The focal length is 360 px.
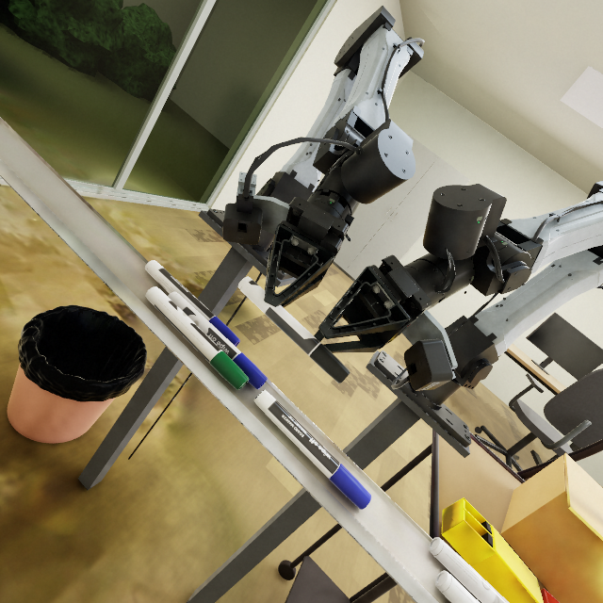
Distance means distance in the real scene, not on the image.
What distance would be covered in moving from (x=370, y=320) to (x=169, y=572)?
3.221ft

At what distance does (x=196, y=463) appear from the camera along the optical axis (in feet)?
4.001

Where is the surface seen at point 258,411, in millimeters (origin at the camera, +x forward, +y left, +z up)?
(350, 42, -107)

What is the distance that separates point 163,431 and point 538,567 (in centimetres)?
108.1

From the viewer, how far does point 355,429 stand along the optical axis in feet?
6.581

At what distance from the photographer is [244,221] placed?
1.276 feet

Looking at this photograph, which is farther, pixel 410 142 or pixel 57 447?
pixel 57 447

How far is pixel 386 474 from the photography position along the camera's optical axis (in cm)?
185.4

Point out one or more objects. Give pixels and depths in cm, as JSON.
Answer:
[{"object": "blue marker", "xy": [329, 464], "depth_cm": 33.0}, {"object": "round waste bin", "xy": [65, 340], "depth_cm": 106.7}]

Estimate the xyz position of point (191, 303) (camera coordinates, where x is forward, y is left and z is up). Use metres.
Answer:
(0.398, 0.122, -0.003)

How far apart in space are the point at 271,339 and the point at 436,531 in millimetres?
1755

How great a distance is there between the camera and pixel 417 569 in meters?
0.318

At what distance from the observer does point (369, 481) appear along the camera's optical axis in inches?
14.59

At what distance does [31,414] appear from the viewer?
0.917m

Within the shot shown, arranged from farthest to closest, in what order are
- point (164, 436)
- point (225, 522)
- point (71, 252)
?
1. point (71, 252)
2. point (164, 436)
3. point (225, 522)

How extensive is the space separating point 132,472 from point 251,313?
1328mm

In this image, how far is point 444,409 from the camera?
629mm

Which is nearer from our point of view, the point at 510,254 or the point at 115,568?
the point at 510,254
